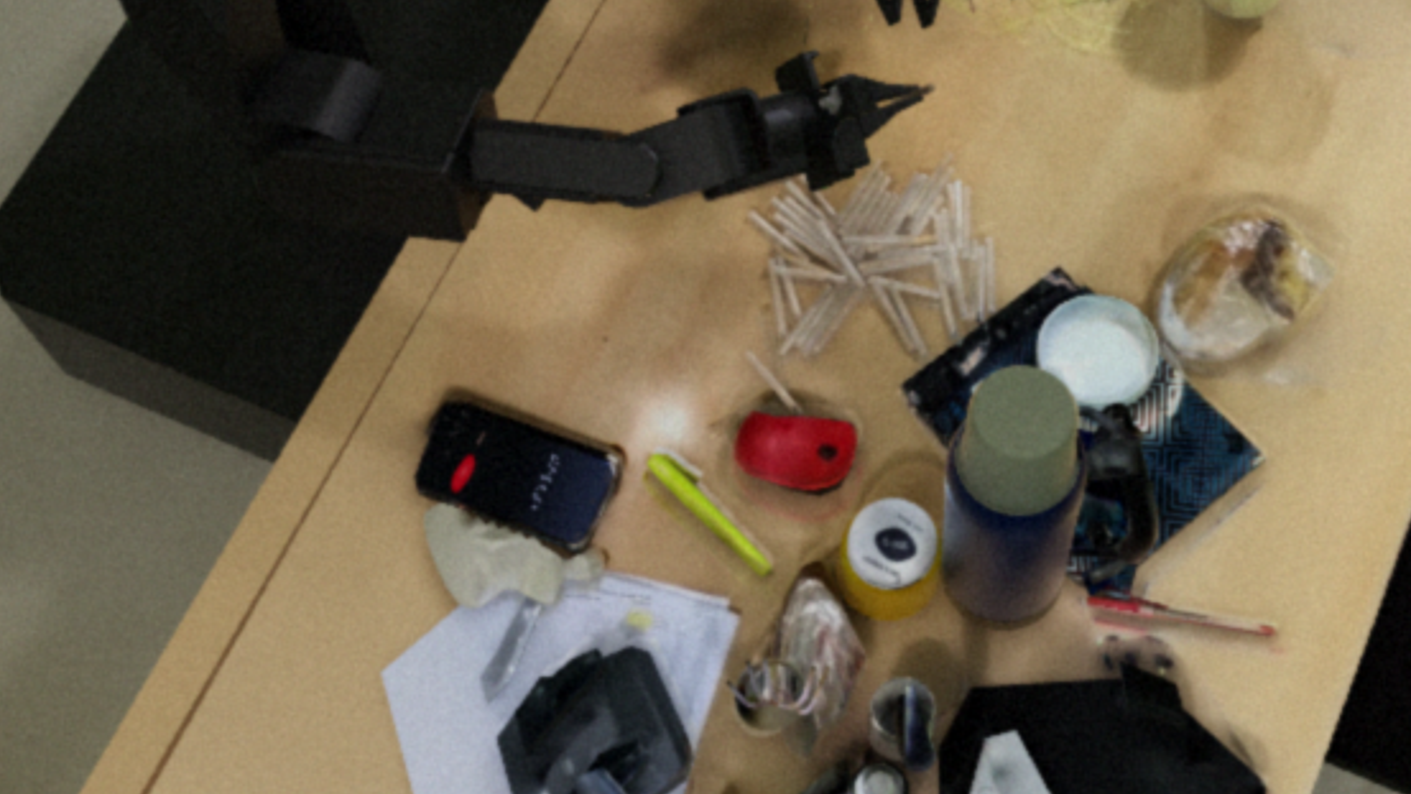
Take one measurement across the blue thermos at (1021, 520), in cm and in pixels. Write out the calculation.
Real size ~ 15.3 cm
Edges: (944, 530), (1155, 505)
Size in pixels = sqrt((1155 - 944)**2 + (530 - 505)**2) = 212 px
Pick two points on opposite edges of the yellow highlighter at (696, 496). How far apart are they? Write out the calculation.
Real size ~ 13.4 cm
Edges: (654, 454), (770, 570)
Size in pixels = sqrt((770 - 654)**2 + (570 - 454)**2) = 164 px
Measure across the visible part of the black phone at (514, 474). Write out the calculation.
Real size ~ 15.9 cm
Edges: (428, 440), (606, 510)
Size in pixels = sqrt((606 - 428)**2 + (510 - 440)**2) = 191 px
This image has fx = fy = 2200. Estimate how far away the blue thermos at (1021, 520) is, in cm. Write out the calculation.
Depth = focal length * real size / size in pixels = 2200 * 15.3 / 212 = 158.8 cm
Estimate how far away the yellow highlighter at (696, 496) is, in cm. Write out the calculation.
Depth = focal length * real size / size in pixels = 2200 * 13.4 / 164 = 179.8 cm
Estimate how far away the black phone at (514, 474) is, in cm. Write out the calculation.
Depth = focal length * real size / size in pixels = 2200 * 15.9 / 191 = 183.1 cm
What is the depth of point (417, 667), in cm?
170.7
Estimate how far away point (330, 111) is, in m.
1.694
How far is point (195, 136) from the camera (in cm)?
248.1
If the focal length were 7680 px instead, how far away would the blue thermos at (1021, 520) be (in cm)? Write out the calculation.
Depth = focal length * real size / size in pixels = 7680 * 15.3 / 212 = 554.3 cm
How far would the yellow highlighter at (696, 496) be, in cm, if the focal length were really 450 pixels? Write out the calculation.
Depth = focal length * real size / size in pixels = 450 * 13.4 / 164 = 36.8 cm
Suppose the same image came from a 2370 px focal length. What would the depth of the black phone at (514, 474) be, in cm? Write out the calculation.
Depth = focal length * real size / size in pixels = 2370 * 15.9 / 191 = 197.3 cm
